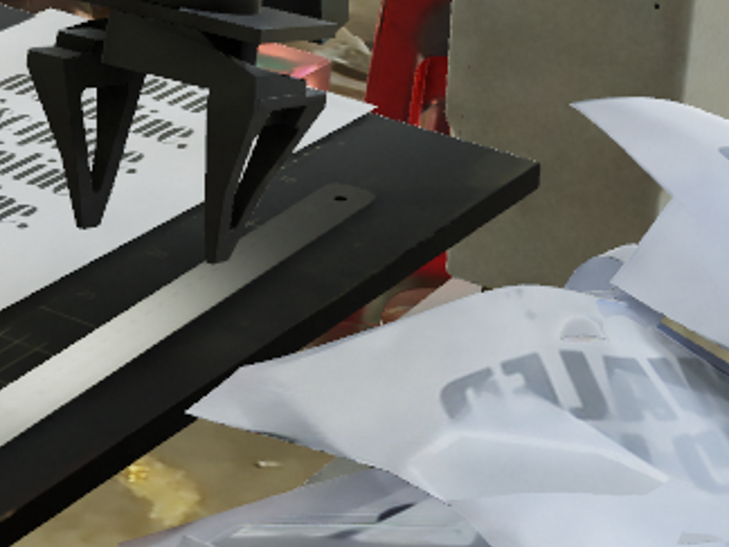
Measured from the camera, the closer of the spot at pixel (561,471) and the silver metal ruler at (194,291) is the spot at pixel (561,471).
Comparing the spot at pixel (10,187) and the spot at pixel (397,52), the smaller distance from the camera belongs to the spot at pixel (10,187).
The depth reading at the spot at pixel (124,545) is 34.5 in.
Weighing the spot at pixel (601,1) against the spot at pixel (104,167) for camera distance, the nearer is the spot at pixel (104,167).
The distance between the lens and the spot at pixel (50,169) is 44.5 in.
